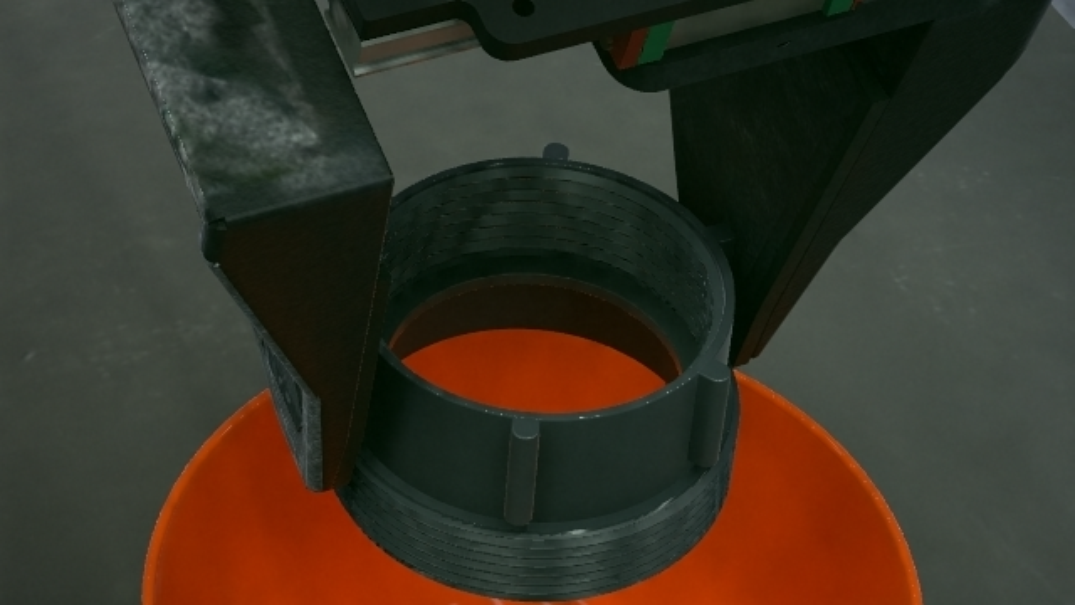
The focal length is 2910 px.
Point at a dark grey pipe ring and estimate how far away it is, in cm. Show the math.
Location: (479, 261)
Edge pixels: (510, 599), (595, 164)
Size in pixels = sqrt((595 - 510)**2 + (599 - 164)**2) = 443 px
Physical size ~ 6.1 cm
Depth = focal length * physical size / size in pixels = 2910 * 6.1 / 443 = 40.1 cm
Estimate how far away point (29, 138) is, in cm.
57.8
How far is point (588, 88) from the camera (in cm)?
60.1
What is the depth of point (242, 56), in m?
0.320
